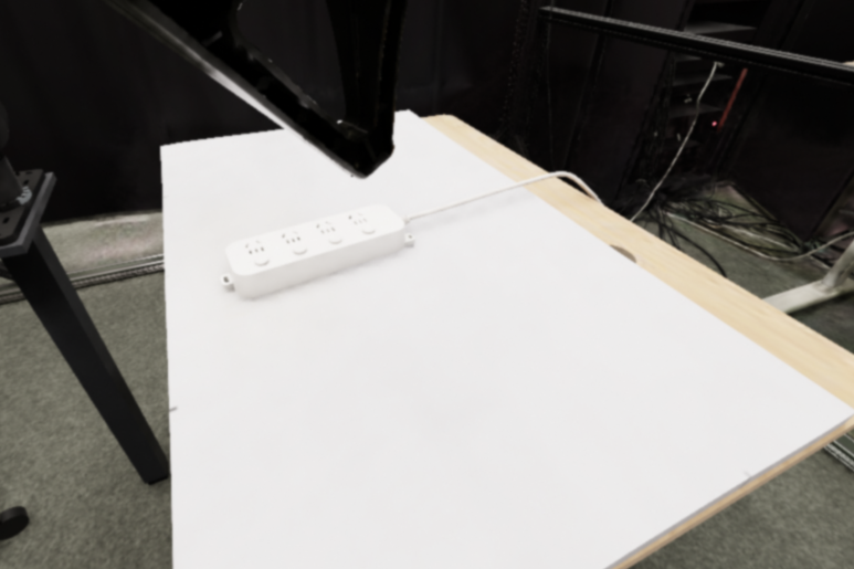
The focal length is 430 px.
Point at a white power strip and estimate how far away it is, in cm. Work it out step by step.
Pixel: (285, 255)
Edges: (222, 275), (405, 224)
Size in the image = √((405 - 222)² + (275 - 224)²) = 190 px
Actual size ≈ 21.3 cm
Distance from the camera = focal length × actual size / size in the image = 430 × 21.3 / 190 = 48.2 cm
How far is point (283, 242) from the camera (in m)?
0.481
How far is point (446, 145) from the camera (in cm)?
78.0
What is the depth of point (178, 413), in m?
0.342
